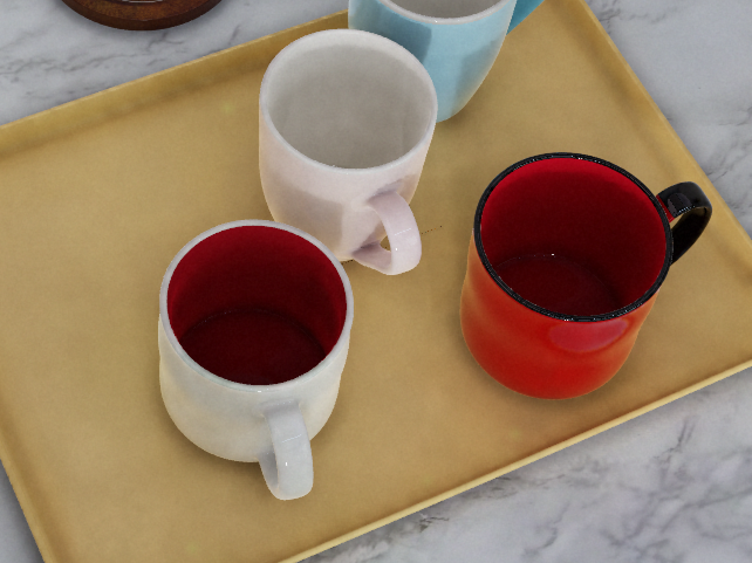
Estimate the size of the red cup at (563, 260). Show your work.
True span ≈ 11.5 cm
Edges: (493, 378), (620, 167)
Span in the image = √((620 − 493)² + (378 − 167)²) = 246 px
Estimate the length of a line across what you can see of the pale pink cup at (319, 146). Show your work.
True span ≈ 7.6 cm
Edges: (258, 139), (425, 158)
Span in the image = √((425 − 258)² + (158 − 139)²) = 168 px
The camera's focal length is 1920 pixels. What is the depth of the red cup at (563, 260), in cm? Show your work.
Distance from the camera = focal length × true span ÷ span in the image = 1920 × 11.5 ÷ 246 = 89.8 cm
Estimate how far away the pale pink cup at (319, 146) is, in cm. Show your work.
Distance from the camera = focal length × true span ÷ span in the image = 1920 × 7.6 ÷ 168 = 86.9 cm
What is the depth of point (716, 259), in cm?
95.8
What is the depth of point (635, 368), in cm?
92.0
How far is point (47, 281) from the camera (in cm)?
92.6
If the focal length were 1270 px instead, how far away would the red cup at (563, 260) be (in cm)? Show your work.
Distance from the camera = focal length × true span ÷ span in the image = 1270 × 11.5 ÷ 246 = 59.4 cm
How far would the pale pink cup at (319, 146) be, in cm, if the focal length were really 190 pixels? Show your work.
Distance from the camera = focal length × true span ÷ span in the image = 190 × 7.6 ÷ 168 = 8.6 cm
